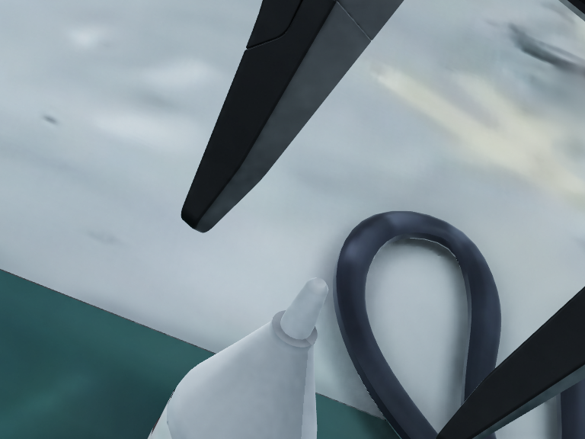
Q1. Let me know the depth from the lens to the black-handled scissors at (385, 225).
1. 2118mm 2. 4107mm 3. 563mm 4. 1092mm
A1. 3

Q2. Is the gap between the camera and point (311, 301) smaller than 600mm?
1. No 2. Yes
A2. 2

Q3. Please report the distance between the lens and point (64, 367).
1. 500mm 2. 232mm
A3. 1

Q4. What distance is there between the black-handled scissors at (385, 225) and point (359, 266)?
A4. 20mm.

